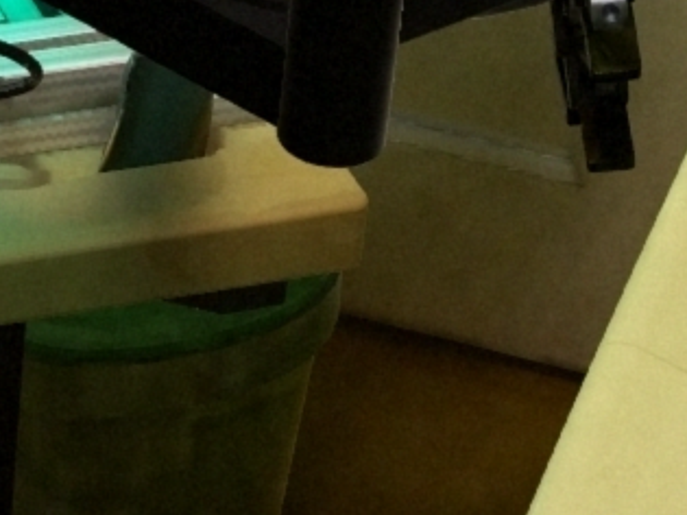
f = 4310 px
Hey, which is nearer the camera, pixel (596, 293) or pixel (169, 112)? The nearer one is pixel (169, 112).
Compute the norm of the vector from pixel (432, 459) to pixel (169, 112). Roughly 1.37 meters.
Work out how far pixel (480, 116) is from the camera's viewpoint. I'd estimate 3.02 meters.
What is the distance between the camera and pixel (417, 470)? Close to 3.01 meters.
From where this photo was taken, how far away is pixel (432, 459)? That's 3.02 meters.
How far is pixel (500, 173) from where the picture was taken? That's 3.03 meters.
